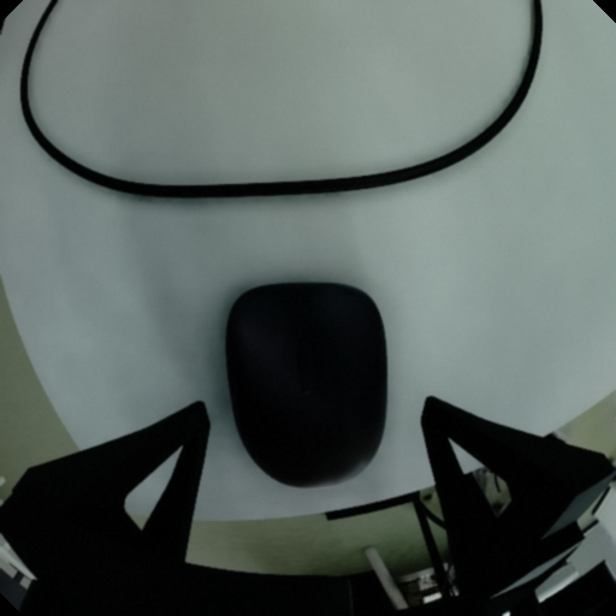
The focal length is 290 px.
The camera sees the black cable at 507,112 at a depth of 9.2 cm.
The Euclidean distance from the black cable at 507,112 to the surface at 483,552 measures 17.4 cm.
Relative to the camera, the black computer mouse at 301,357 sits at a depth of 9.5 cm.
The black computer mouse at 301,357 lies at a distance from the surface at 341,226 of about 5.5 cm.
From the viewpoint of this photo, the surface at 341,226 is 11.4 cm away.
From the viewpoint of this photo, the surface at 388,270 is 11.9 cm away.
The distance between the lens and the surface at 582,220 is 10.9 cm.
Seen from the camera, the surface at 338,296 lies at a depth of 10.2 cm.
